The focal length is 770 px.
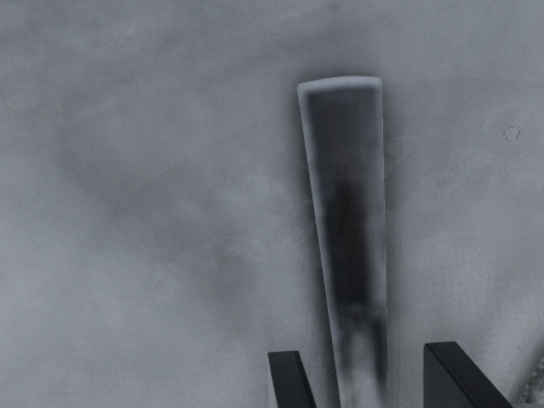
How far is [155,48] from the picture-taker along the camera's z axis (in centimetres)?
17.4

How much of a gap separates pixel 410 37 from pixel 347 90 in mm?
20

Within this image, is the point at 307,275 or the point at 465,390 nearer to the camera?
the point at 465,390

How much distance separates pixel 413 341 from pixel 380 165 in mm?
46

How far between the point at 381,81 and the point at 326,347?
0.066m

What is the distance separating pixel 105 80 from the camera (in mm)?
174

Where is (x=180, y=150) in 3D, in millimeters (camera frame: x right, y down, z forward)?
(-21, -13, 180)

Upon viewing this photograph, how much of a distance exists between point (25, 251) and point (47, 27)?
0.172 ft

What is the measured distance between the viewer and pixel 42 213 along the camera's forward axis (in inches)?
7.04

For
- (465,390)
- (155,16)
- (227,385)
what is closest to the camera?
(465,390)

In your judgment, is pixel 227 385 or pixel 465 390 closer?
pixel 465 390

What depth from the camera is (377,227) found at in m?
0.182

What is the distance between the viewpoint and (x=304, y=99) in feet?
0.587

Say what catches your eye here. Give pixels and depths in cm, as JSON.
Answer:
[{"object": "fork", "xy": [347, 148], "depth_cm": 18.0}]

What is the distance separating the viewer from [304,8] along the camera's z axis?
0.580 feet

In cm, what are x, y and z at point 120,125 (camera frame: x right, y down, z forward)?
(-3.5, -1.8, 17.8)

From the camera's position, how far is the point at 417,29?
0.182 m

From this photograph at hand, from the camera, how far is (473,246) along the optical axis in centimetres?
19.3
